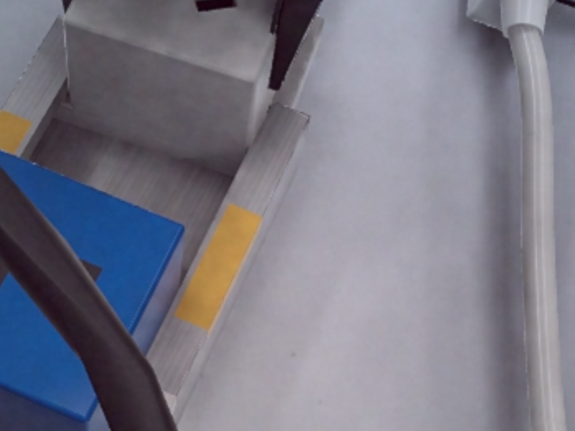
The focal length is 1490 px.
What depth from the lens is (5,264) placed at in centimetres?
13.6

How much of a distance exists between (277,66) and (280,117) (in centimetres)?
1.8

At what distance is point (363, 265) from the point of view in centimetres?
35.4

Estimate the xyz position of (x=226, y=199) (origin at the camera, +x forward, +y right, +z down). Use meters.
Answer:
(0.328, -0.013, -0.003)

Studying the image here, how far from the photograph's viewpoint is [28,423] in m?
0.284

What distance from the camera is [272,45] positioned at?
0.316 m

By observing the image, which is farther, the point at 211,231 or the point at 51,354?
the point at 211,231

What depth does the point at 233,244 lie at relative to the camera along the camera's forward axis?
323 millimetres

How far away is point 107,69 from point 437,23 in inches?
4.09

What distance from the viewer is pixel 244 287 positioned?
0.348 m

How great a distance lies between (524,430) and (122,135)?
11.4cm

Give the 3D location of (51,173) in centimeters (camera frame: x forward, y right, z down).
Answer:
(29.5, -4.7, -0.8)

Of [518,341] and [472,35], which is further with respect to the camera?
[472,35]

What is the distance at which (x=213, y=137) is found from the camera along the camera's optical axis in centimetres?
33.5

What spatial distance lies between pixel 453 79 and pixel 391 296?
65 mm

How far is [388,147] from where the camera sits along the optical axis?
1.216ft

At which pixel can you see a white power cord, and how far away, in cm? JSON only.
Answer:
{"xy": [531, 79], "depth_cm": 35.5}

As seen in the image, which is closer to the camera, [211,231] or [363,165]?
[211,231]
